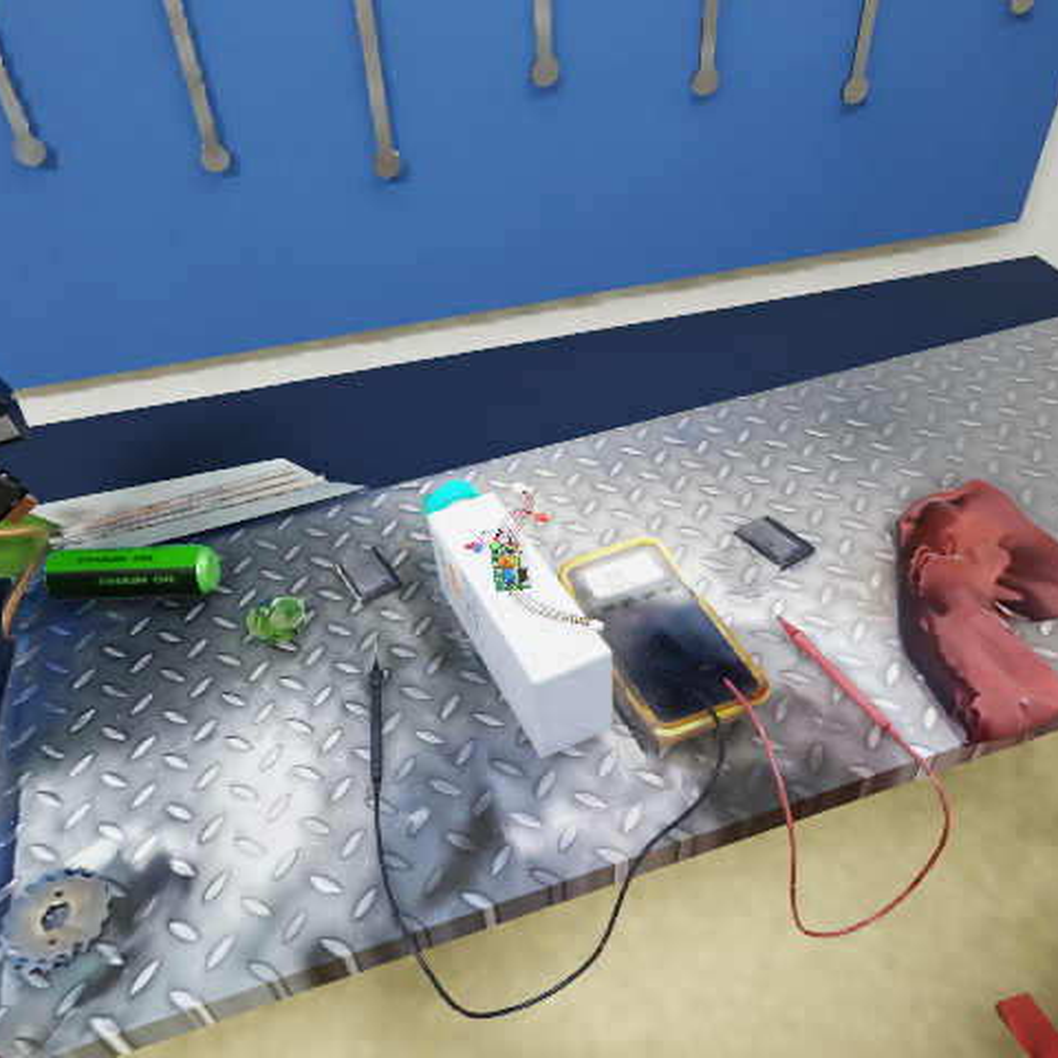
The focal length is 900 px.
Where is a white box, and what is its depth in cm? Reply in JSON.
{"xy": [556, 713], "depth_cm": 65.0}
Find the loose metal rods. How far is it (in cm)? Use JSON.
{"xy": [148, 514], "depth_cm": 92.9}
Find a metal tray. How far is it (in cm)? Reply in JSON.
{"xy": [296, 503], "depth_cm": 92.2}
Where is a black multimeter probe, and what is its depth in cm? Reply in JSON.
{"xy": [375, 706], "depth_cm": 72.2}
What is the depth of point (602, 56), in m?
1.021
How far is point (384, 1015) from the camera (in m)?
1.259
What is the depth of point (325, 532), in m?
0.901
